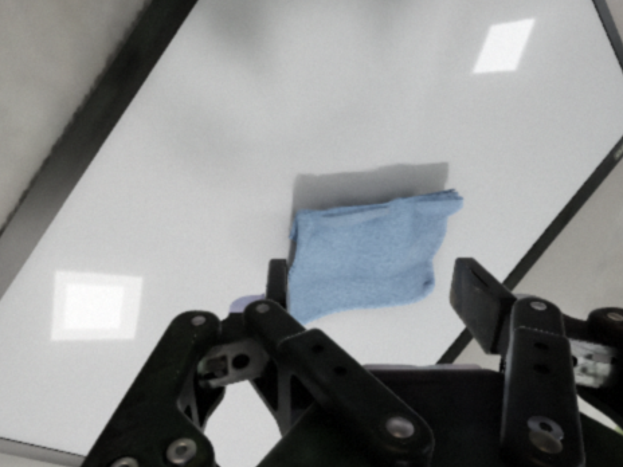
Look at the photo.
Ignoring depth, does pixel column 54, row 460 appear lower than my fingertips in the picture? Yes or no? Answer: Yes
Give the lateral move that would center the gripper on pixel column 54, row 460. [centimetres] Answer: Left 22.2 centimeters
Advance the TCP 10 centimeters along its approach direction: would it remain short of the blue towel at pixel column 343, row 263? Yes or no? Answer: Yes
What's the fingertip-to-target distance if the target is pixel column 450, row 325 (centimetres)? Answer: 30.0 centimeters
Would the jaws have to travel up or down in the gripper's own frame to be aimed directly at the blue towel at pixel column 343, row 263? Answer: Down
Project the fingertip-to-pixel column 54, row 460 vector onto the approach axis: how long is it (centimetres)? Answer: 7.0 centimeters
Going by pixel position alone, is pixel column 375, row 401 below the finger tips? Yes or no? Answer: Yes
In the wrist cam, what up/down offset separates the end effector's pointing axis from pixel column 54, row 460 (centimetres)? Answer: Down 20.5 centimeters
